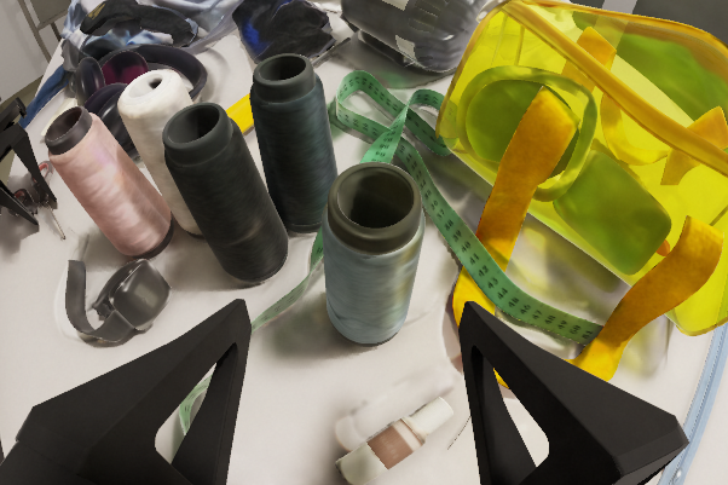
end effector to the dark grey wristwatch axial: 6 centimetres
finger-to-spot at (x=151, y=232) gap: 18 centimetres
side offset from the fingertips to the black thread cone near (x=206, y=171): Left 6 centimetres
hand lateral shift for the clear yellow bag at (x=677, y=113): Right 23 centimetres
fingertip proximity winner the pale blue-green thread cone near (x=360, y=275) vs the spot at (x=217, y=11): The pale blue-green thread cone near (x=360, y=275)
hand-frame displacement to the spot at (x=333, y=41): Left 3 centimetres, up 9 centimetres, forward 36 centimetres
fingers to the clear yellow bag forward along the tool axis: 10 centimetres
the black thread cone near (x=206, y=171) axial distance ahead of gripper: 5 centimetres
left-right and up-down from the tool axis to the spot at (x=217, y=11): Left 18 centimetres, up 14 centimetres
